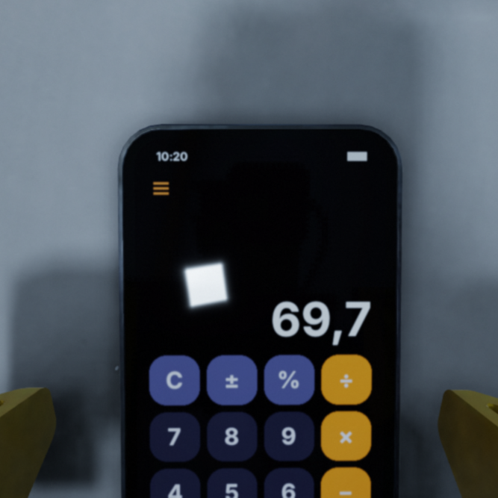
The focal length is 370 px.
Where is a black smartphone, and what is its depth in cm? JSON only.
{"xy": [274, 337], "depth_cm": 9.8}
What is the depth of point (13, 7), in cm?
10.6
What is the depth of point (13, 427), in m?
0.077
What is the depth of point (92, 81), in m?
0.107
